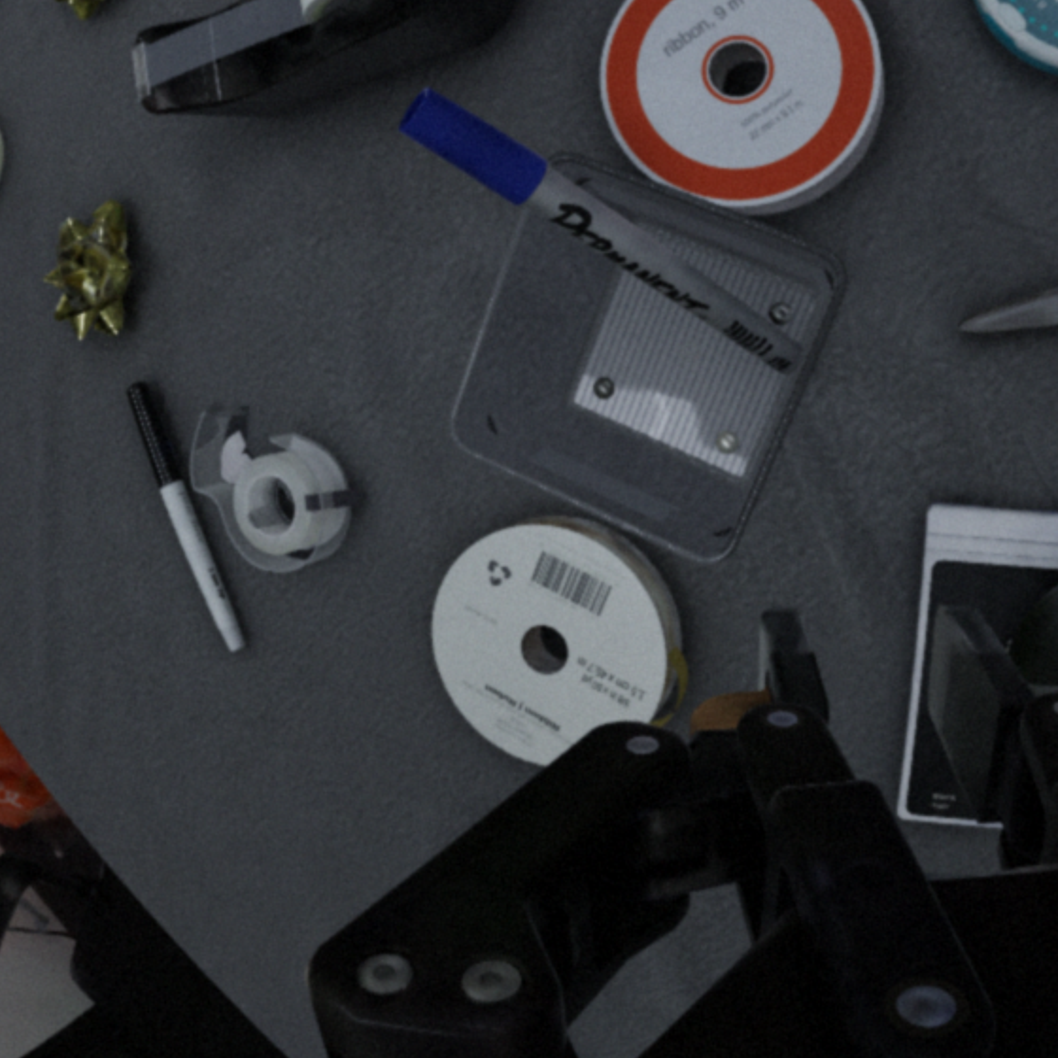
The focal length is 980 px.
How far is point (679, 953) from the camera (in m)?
0.414
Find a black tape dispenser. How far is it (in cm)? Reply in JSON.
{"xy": [291, 57], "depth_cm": 33.1}
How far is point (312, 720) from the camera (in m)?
0.444
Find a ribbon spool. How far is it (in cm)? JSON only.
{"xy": [803, 153], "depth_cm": 31.2}
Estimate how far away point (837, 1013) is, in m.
0.074
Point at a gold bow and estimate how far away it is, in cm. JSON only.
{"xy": [99, 255], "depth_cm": 40.0}
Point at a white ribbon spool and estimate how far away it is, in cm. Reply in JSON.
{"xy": [577, 586], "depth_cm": 37.0}
